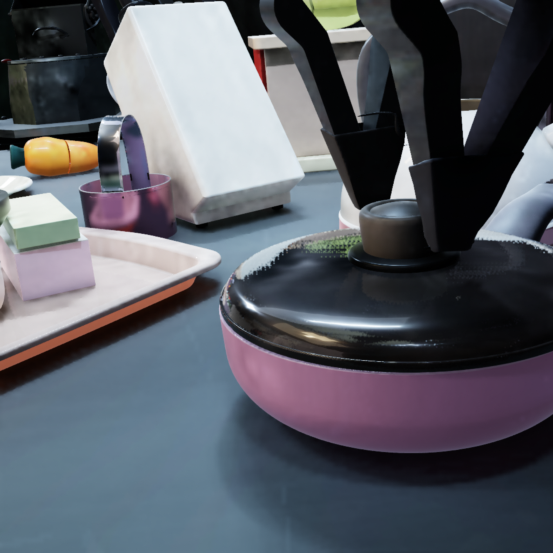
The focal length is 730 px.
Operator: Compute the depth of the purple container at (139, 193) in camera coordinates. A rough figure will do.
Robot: About 42 cm
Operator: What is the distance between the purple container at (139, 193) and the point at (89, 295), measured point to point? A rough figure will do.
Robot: About 9 cm
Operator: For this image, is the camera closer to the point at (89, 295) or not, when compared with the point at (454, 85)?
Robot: No
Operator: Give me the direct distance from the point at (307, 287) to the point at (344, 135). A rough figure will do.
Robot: About 6 cm
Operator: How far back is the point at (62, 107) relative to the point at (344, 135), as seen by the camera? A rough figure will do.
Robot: About 63 cm
